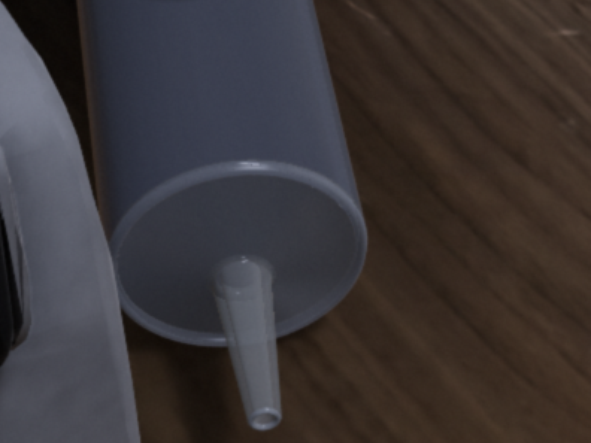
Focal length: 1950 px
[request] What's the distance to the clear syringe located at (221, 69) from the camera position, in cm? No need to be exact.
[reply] 35 centimeters.
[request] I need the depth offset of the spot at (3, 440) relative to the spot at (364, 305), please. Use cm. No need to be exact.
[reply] -16 centimeters.
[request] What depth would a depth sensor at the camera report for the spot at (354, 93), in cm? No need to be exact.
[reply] 41 centimeters.
